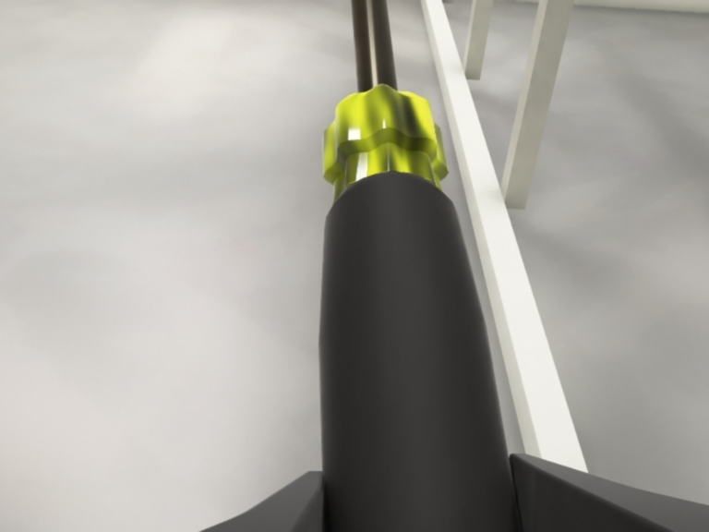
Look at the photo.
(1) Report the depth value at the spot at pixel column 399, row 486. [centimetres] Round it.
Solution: 10 centimetres.
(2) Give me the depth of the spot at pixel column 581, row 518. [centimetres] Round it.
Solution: 8 centimetres.
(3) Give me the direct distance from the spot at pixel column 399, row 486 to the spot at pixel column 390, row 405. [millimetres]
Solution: 12 millimetres.
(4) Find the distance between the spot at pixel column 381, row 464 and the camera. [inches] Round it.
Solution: 4 inches.
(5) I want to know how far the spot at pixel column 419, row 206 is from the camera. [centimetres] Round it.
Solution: 13 centimetres.
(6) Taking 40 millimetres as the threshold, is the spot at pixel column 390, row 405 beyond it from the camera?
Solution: Yes.
